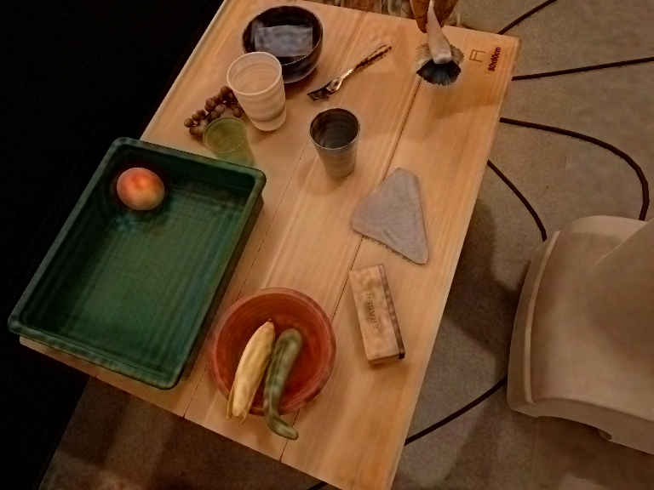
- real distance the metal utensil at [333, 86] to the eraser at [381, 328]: 0.456 metres.
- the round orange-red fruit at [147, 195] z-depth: 0.726 metres.
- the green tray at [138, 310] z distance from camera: 0.708 metres.
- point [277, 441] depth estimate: 0.616 metres.
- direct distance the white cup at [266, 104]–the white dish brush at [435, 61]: 0.264 metres.
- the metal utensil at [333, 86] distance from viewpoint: 0.838 metres.
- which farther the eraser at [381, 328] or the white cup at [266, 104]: The white cup.
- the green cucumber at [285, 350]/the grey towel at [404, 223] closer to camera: The green cucumber.
